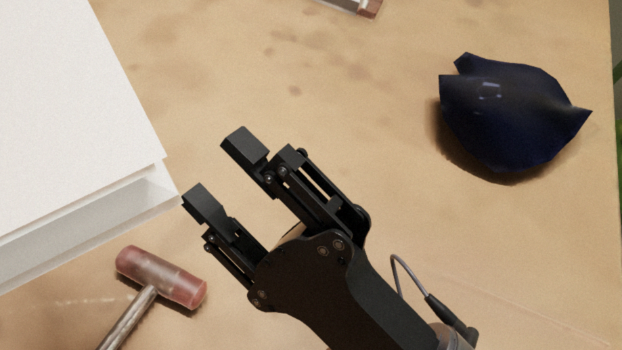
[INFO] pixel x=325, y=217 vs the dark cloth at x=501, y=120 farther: the dark cloth at x=501, y=120
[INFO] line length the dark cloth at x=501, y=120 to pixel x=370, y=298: 0.431 meters
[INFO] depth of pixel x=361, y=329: 0.229 meters
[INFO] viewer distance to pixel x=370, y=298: 0.228 meters
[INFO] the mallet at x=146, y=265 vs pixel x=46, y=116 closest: pixel x=46, y=116
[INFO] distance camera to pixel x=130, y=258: 0.440 meters
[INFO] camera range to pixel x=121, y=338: 0.408 meters
